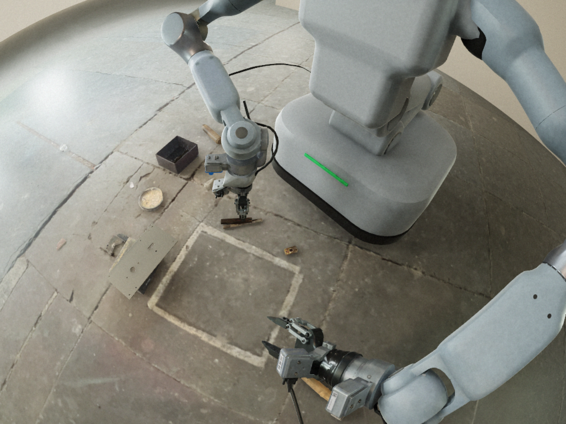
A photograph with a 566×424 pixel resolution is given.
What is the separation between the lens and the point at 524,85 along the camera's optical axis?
0.242m

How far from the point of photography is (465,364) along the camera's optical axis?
0.766 feet

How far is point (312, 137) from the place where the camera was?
0.764 meters

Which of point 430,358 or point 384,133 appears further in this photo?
point 384,133

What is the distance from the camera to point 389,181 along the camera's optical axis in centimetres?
68.7

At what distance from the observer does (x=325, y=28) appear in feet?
1.426

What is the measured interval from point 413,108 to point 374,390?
0.791 m

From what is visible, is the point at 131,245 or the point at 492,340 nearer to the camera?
the point at 492,340

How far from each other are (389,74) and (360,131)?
304 mm

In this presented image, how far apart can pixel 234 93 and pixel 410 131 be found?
0.609 m

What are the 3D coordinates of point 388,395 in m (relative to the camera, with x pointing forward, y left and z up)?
(0.274, -0.135, -0.233)

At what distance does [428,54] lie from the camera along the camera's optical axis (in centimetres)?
34.9

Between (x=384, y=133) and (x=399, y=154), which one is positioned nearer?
(x=384, y=133)

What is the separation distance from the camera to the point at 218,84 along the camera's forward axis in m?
0.546

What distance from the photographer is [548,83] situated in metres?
0.208

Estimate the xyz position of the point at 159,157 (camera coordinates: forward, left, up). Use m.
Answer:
(0.940, 0.465, 0.205)

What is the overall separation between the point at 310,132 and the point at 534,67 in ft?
2.007
